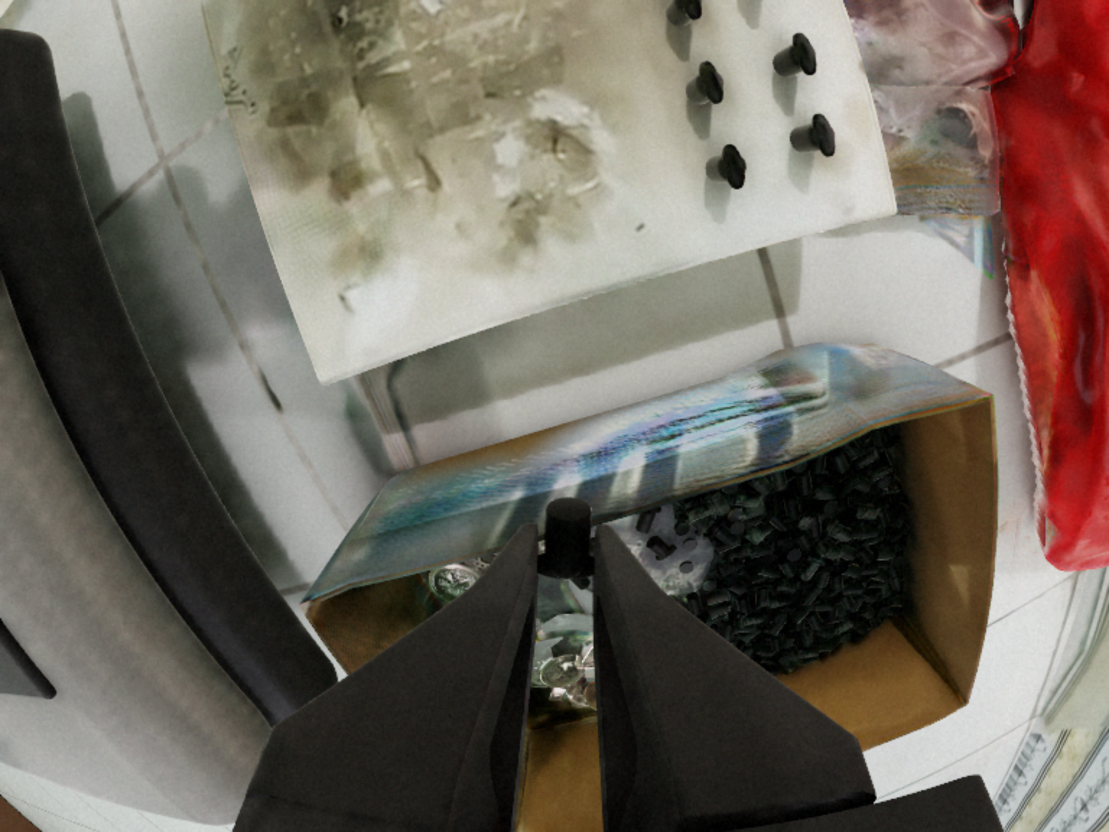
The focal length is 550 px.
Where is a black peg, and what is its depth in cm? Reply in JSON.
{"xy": [576, 558], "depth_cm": 10.8}
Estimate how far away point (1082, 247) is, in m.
0.178
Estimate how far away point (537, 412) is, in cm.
31.5
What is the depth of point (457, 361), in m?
0.305
